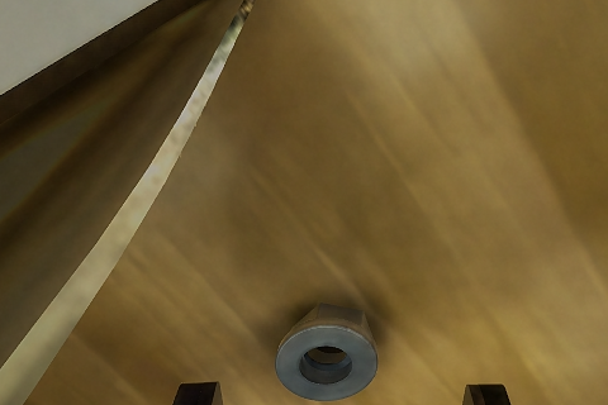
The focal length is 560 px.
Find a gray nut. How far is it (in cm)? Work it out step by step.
Location: (322, 323)
Opposite edges: (280, 344), (378, 362)
Size in the image = sqrt((378 - 280)^2 + (362 - 344)^2) = 100 px
Actual size: about 2.3 cm
Distance = focal length * actual size / size in the image = 560 * 2.3 / 100 = 12.9 cm
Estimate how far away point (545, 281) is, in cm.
13.4
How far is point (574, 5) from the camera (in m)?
0.11
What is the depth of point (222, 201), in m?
0.12
